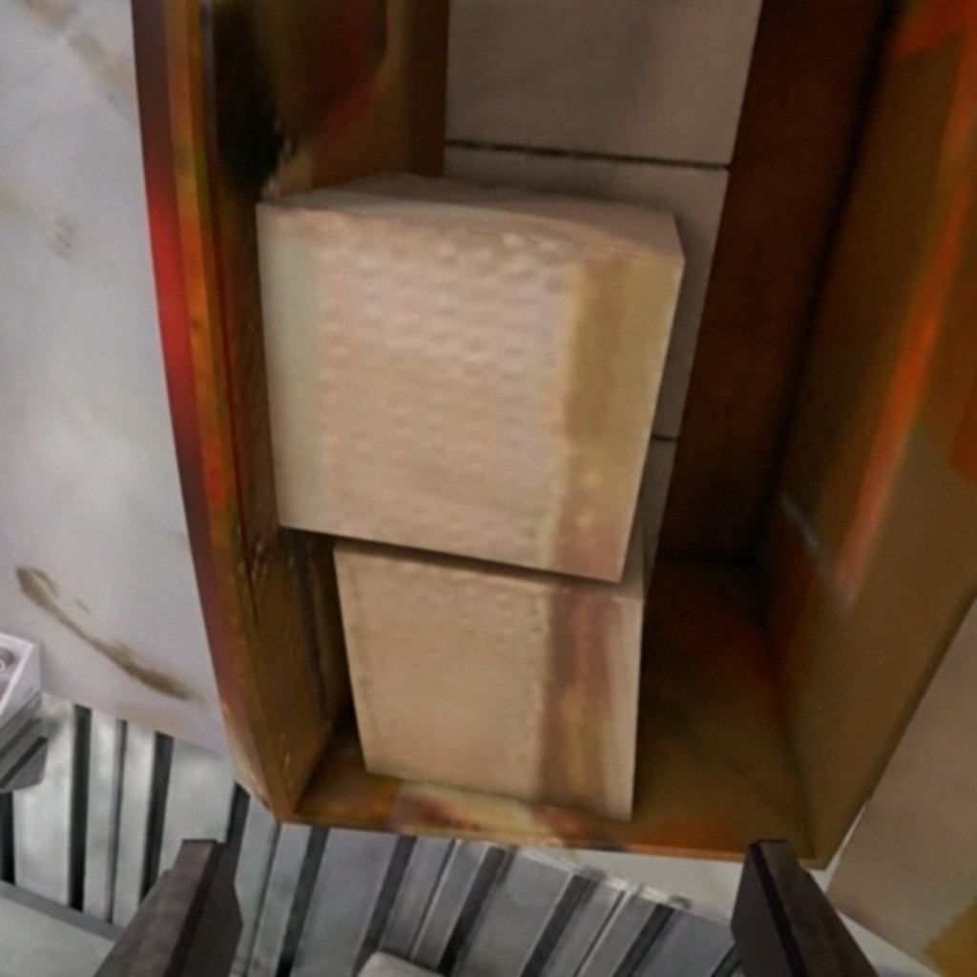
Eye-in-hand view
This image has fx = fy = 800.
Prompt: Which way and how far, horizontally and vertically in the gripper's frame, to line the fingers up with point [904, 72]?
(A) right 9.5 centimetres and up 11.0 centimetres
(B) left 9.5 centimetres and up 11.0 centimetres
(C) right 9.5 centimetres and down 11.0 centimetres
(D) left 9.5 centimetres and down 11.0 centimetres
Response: (A)

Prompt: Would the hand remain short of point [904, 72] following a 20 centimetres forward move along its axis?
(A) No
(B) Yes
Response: (A)

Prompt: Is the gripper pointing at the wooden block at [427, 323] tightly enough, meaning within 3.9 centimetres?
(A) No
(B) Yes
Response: (A)

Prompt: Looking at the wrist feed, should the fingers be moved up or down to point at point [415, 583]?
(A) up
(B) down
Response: (A)

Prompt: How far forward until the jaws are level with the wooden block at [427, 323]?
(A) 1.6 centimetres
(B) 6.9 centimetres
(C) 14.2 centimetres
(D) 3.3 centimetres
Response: (D)

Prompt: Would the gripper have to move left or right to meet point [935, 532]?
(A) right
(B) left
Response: (A)

